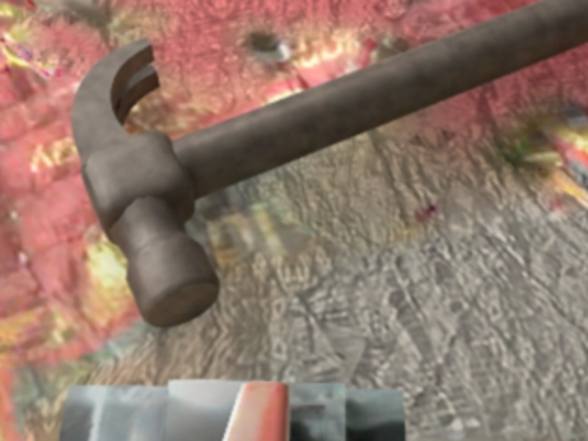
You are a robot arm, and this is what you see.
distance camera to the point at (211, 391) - 22.7 cm
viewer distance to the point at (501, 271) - 30.5 cm
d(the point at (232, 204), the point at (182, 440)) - 11.8 cm
